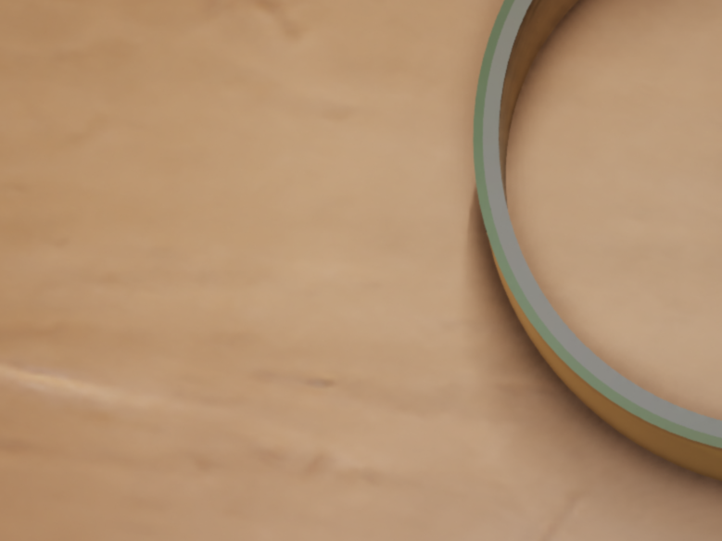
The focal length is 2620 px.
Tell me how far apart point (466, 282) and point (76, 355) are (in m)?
0.052

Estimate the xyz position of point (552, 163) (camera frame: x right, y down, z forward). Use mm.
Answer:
(25, -14, 345)

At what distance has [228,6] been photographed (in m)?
0.358

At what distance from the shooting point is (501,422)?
336 mm

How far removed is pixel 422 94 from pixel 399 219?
0.018m

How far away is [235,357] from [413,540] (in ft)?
0.112

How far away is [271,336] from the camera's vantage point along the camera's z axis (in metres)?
0.344

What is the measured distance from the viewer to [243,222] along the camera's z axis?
0.349 metres

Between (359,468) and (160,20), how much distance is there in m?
0.069

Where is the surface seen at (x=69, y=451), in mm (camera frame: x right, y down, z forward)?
(-38, 24, 343)

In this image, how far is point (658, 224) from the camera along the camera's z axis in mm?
341

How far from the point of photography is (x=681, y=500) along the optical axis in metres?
0.331

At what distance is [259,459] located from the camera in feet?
1.113

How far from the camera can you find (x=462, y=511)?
0.334 metres

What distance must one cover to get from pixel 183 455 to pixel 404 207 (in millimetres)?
44

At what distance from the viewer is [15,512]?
0.341 metres

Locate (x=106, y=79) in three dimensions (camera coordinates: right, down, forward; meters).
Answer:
(-0.035, -0.026, 0.357)

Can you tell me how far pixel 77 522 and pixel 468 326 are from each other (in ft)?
0.186
